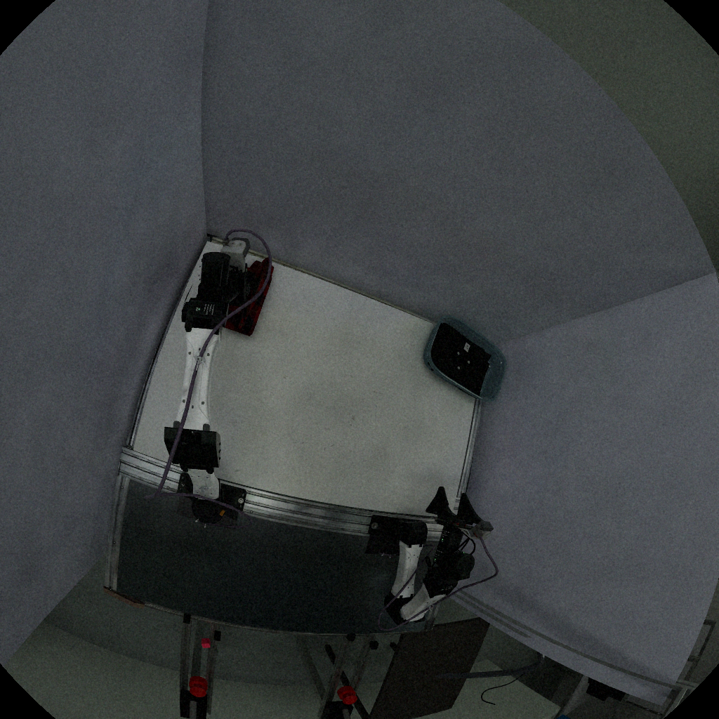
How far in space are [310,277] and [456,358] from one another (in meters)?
0.59

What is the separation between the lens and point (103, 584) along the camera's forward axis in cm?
110.6

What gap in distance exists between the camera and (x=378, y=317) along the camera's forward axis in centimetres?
110.1

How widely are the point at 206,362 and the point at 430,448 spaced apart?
828mm

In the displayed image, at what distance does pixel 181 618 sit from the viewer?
48.57 inches

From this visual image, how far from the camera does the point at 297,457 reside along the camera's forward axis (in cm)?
93.1

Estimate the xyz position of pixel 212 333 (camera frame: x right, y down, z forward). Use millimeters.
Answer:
(-256, -46, 524)

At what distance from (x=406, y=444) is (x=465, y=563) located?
47.4 cm

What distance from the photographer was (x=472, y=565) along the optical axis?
0.65 m

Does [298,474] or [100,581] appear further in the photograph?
[100,581]

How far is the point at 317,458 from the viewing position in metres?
0.95

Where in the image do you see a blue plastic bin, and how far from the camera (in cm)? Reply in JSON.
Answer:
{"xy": [495, 385], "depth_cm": 117.2}

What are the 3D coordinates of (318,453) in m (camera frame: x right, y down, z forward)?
(-0.125, 0.286, 0.956)

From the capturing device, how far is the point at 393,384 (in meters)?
1.08

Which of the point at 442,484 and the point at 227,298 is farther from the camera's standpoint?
the point at 442,484

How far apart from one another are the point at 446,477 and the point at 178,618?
1.72 meters

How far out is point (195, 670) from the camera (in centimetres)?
81.0

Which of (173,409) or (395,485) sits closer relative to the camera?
(173,409)
